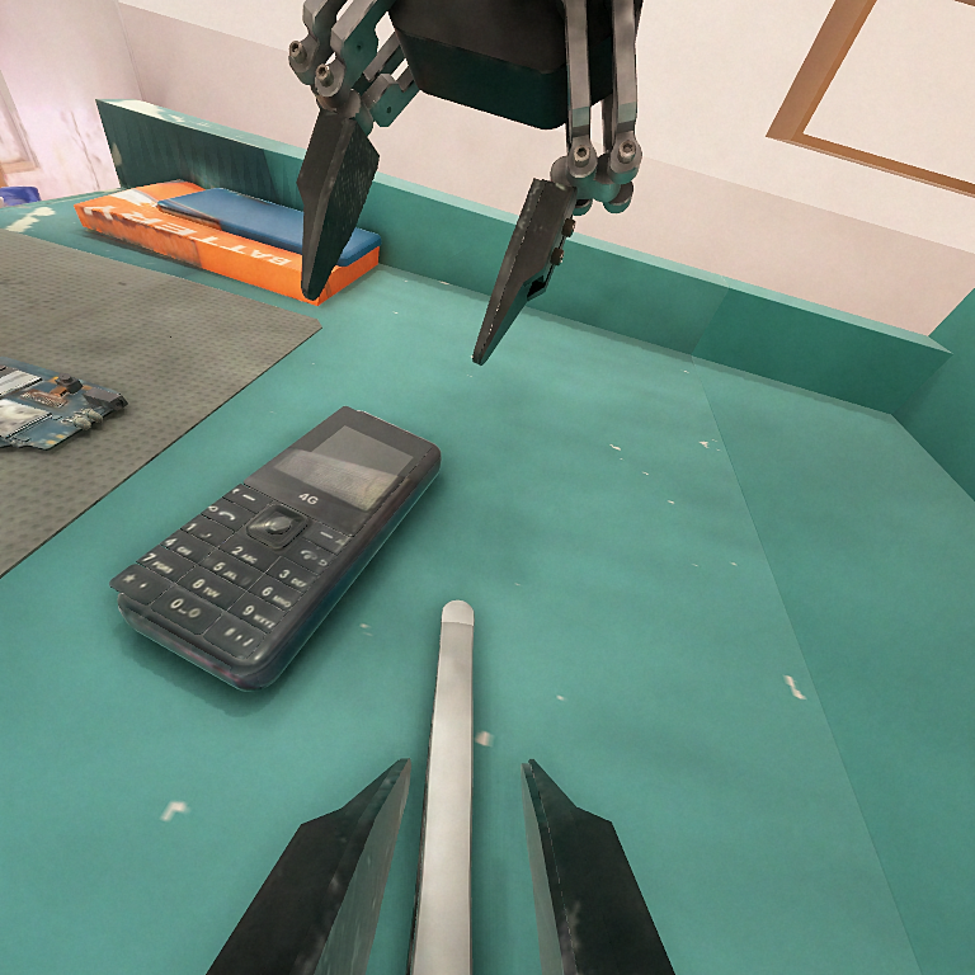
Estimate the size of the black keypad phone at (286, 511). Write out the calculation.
True size ~ 12.4 cm
Endpoints: (175, 653), (365, 411)
Apparent size = sqrt((365 - 175)**2 + (653 - 411)**2) = 308 px
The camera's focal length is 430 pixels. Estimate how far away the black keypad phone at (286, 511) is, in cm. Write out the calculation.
Depth = focal length * true size / apparent size = 430 * 12.4 / 308 = 17.3 cm
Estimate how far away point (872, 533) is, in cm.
25.9
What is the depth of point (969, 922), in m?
0.126
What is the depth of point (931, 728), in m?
0.171
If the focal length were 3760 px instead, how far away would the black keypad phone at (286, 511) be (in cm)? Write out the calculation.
Depth = focal length * true size / apparent size = 3760 * 12.4 / 308 = 151.4 cm
